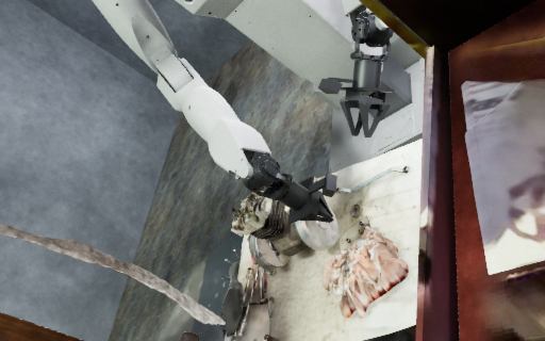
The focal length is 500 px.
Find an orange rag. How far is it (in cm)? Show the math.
Position in the image: (357, 277)
Endpoints: (338, 295), (395, 244)
Apparent span = sqrt((395 - 338)^2 + (295 - 244)^2) = 76 px
Real span: about 17.9 cm
Depth = focal length * real span / apparent span = 500 * 17.9 / 76 = 117.8 cm
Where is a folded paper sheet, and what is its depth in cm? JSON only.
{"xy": [478, 102], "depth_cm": 70.5}
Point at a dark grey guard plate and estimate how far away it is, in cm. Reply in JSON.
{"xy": [235, 288], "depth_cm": 144.7}
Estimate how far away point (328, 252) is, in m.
1.247
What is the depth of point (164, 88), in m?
1.300
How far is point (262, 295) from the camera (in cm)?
135.8
